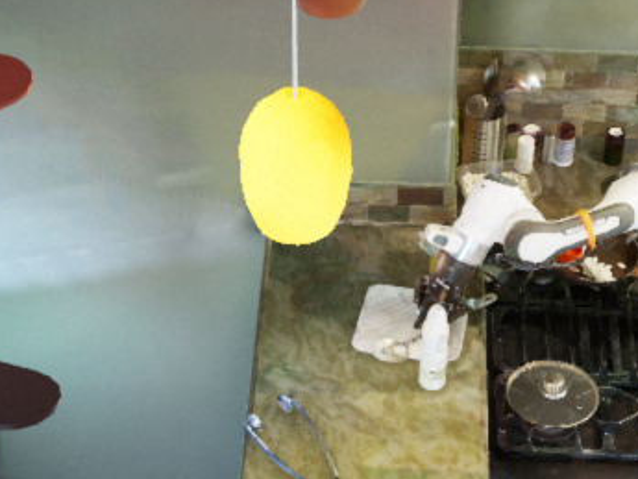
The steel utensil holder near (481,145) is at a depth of 4.4 metres.
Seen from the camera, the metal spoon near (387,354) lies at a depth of 3.8 metres.
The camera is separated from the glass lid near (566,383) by 3.8 metres.
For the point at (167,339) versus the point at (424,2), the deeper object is the point at (167,339).
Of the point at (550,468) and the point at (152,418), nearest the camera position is the point at (550,468).
